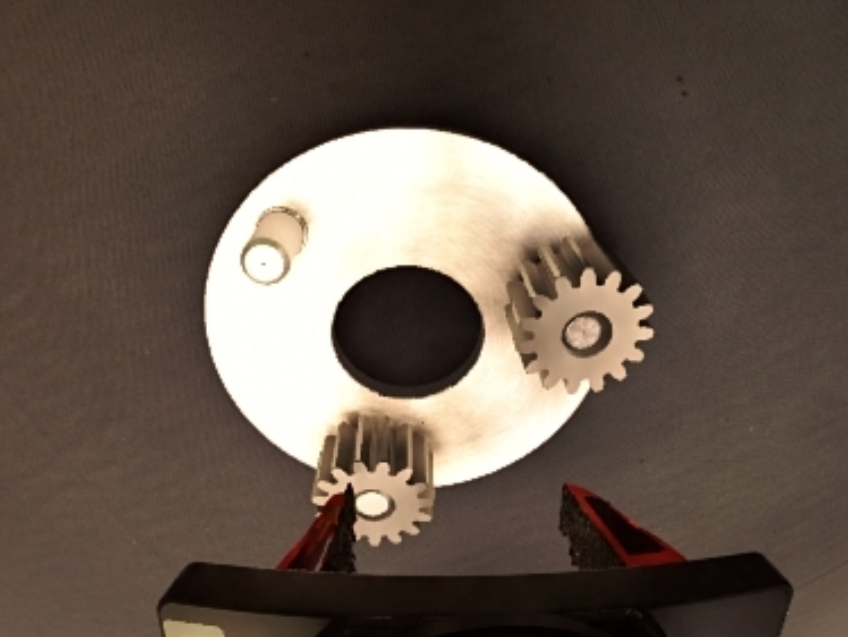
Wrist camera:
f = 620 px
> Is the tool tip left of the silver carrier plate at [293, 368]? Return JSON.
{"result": false}
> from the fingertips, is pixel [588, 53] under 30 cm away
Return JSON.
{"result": true}
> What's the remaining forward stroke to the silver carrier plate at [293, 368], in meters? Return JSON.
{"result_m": 0.037}
